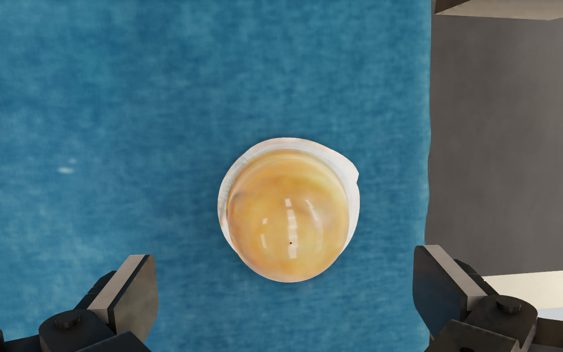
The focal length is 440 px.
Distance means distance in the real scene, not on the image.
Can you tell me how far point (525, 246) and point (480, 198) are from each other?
0.432 feet

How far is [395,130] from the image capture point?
0.273 metres

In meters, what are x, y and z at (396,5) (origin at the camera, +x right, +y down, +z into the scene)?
(0.067, -0.099, 0.257)

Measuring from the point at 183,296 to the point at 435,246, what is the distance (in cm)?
20.0

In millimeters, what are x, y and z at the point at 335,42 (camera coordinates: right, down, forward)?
(32, -78, 261)

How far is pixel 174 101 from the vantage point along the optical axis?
0.877ft

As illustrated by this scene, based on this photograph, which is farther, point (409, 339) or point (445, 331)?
point (409, 339)

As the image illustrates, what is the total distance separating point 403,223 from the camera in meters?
0.286

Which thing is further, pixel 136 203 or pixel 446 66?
pixel 446 66

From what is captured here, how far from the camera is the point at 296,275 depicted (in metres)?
0.234

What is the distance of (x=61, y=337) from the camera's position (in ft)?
0.313

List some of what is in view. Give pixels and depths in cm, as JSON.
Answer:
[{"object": "orange jelly cup", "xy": [282, 210], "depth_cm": 22.4}]

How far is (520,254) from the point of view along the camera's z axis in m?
0.831

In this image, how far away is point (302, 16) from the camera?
0.846 ft

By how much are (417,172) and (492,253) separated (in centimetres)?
64.8

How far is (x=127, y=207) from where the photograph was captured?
0.922 ft

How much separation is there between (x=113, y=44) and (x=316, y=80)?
0.395 feet
